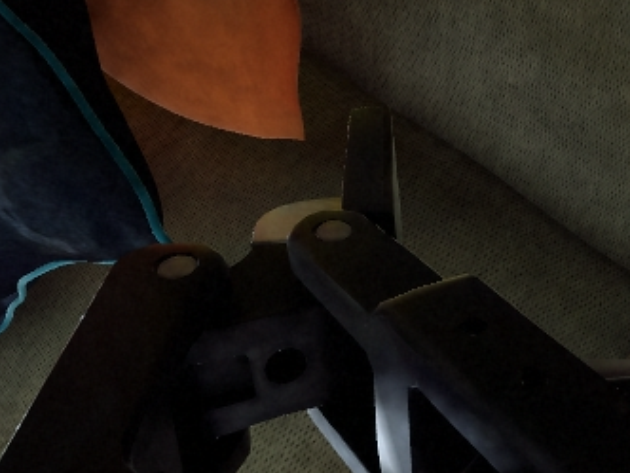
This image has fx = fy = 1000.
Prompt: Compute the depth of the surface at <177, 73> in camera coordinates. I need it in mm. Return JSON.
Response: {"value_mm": 577}

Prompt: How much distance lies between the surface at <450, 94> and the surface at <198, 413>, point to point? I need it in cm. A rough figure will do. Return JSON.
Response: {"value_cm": 51}

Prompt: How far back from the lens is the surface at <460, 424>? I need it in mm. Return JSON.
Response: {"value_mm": 89}

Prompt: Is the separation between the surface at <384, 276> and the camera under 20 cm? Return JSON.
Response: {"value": true}

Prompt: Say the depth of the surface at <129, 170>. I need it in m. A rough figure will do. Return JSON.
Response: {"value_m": 0.38}

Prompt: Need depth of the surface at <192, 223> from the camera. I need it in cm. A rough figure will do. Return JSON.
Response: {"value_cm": 63}

